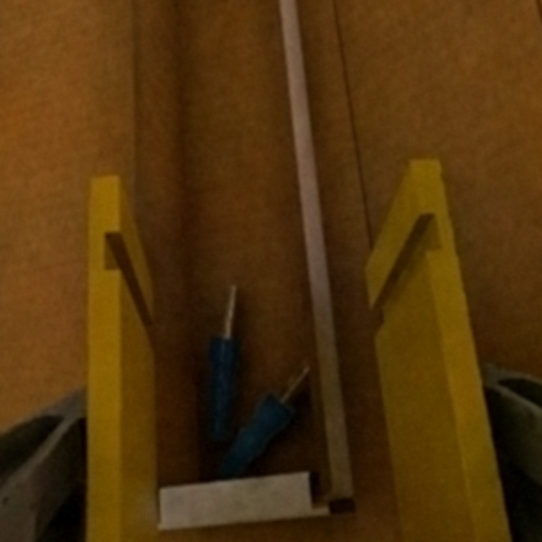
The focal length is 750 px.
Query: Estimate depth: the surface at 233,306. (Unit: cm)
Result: 19.7 cm
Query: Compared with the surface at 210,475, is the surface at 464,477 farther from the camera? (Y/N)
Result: N
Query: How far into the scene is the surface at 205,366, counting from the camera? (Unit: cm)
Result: 20.0 cm
